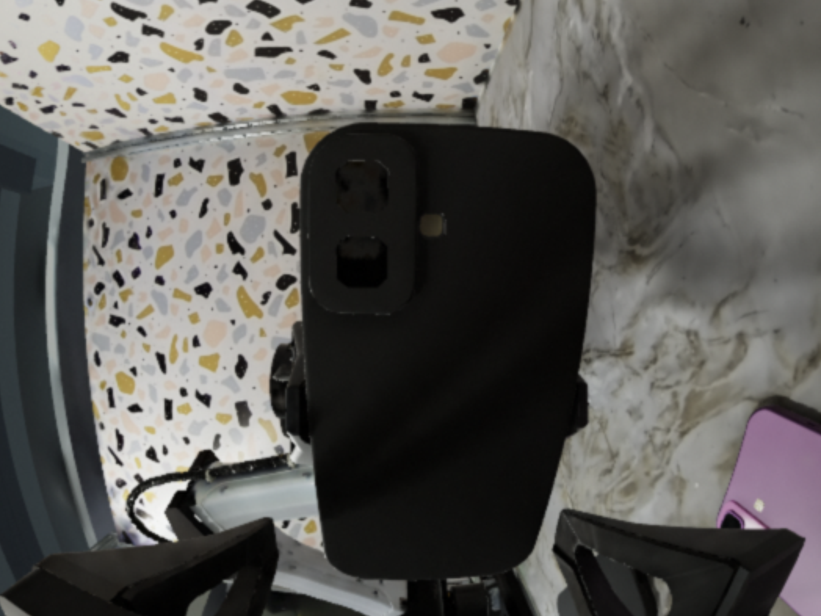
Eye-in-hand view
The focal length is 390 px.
<question>What lateral offset do the fingertips have to make up to be aligned with the point at 390,610? Answer in inches. Answer in a sentence.</question>
<answer>Compared with the fingertips, the point at 390,610 sits off to the side by 0.5 inches to the left.</answer>
<question>What lateral offset do the fingertips have to make up to be aligned with the point at 748,315? Answer in inches. Answer in a sentence.</question>
<answer>Compared with the fingertips, the point at 748,315 sits off to the side by 5.8 inches to the right.</answer>
<question>How deep is the point at 390,610 relative to the fingertips, in the gripper's pointing direction? Answer in inches. Answer in a sentence.</question>
<answer>Ignoring sideways offset, the point at 390,610 is ahead of the fingertips along the gripper's pointing direction by 9.9 inches.</answer>
<question>How much approach distance remains between the fingertips and the point at 748,315? Answer in inches. Answer in a sentence.</question>
<answer>In the pointing direction, the distance still to close between the jaws and the point at 748,315 is 0.7 inches.</answer>
